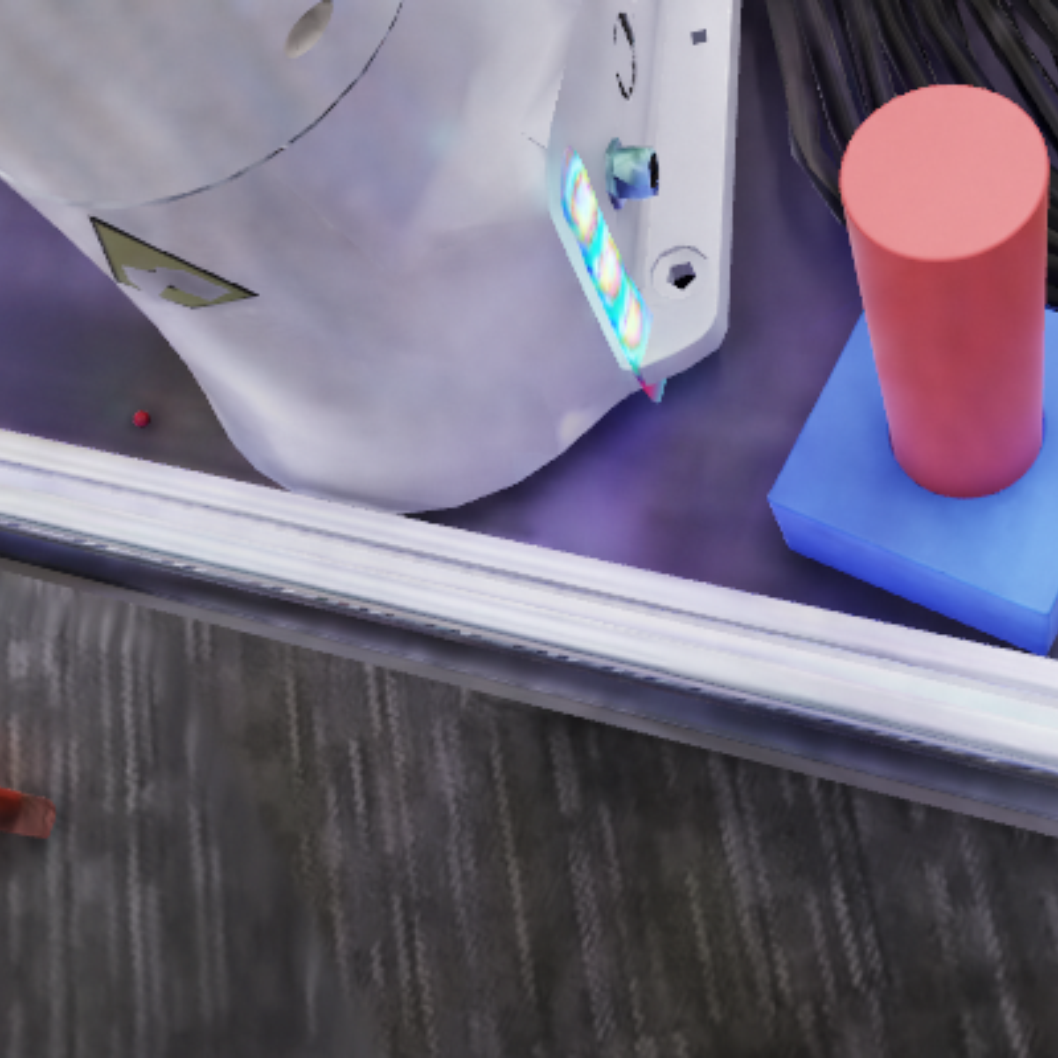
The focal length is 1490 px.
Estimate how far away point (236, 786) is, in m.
1.379
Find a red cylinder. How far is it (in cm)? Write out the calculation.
Location: (972, 273)
Edge pixels: (859, 292), (1044, 292)
Apparent size = 1044 - 859 = 185 px
Actual size ≈ 3.6 cm
Depth = focal length × actual size / apparent size = 1490 × 3.6 / 185 = 29.0 cm
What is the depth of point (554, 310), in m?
0.374
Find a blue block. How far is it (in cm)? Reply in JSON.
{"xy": [1011, 559], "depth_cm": 35.6}
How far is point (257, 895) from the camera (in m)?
1.338
